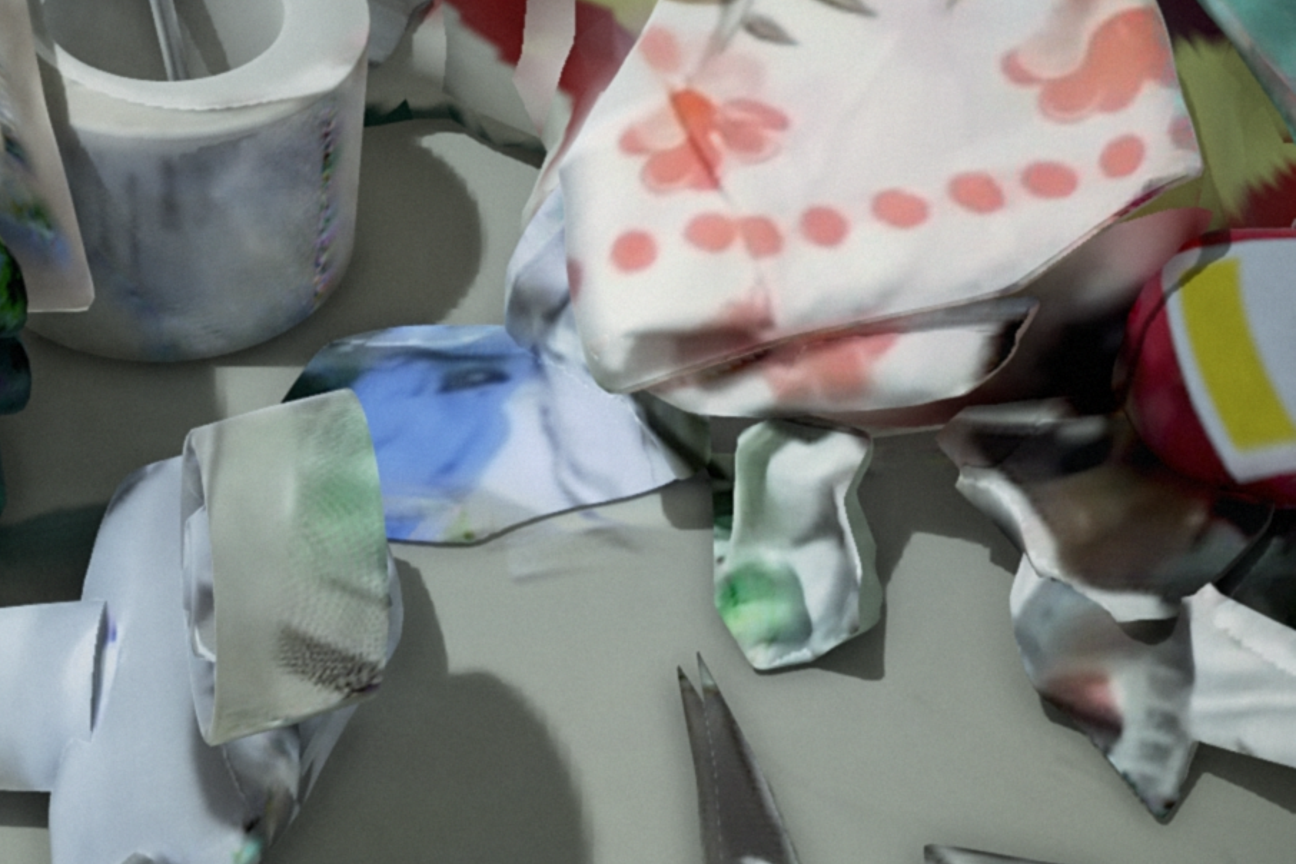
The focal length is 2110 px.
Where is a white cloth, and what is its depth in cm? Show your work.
Position in the image: (764, 262)
Opposite edges: (561, 188), (1174, 56)
Size in the image = √((1174 − 561)² + (188 − 56)²) = 627 px
True size ≈ 19.3 cm
Distance from the camera = focal length × true size / size in the image = 2110 × 19.3 / 627 = 64.9 cm
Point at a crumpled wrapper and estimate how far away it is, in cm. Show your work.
Position in the image: (826, 550)
Opposite edges: (787, 417), (802, 662)
Size in the image = √((802 − 787)² + (662 − 417)²) = 245 px
True size ≈ 7.3 cm
Distance from the camera = focal length × true size / size in the image = 2110 × 7.3 / 245 = 62.9 cm
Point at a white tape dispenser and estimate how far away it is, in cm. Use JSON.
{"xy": [223, 660], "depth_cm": 46.7}
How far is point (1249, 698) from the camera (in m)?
0.59
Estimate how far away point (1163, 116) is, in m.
0.64
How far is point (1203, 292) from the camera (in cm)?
63.8
